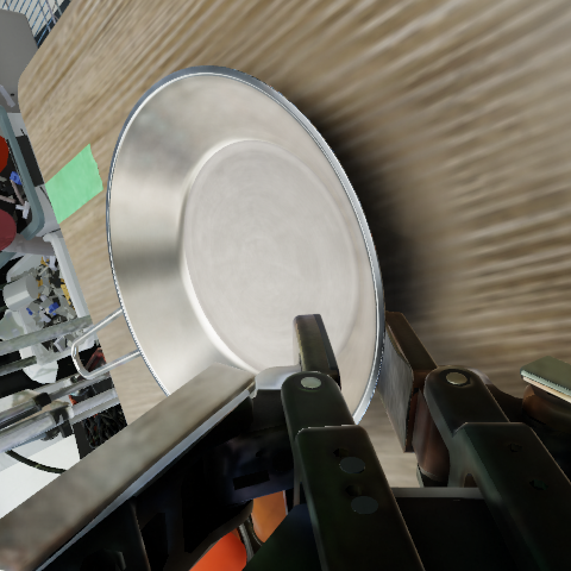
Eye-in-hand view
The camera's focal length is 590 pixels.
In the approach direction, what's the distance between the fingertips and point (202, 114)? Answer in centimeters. 5.8 cm
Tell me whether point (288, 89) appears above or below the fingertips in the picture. above
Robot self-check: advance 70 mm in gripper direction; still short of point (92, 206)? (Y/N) Y
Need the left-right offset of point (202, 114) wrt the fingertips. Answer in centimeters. left by 4.3 cm
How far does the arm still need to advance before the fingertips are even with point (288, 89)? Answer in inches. 1.8 in
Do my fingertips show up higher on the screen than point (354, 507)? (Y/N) Y
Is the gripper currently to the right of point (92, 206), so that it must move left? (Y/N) Y
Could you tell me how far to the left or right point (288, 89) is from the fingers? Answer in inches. left by 0.6 in
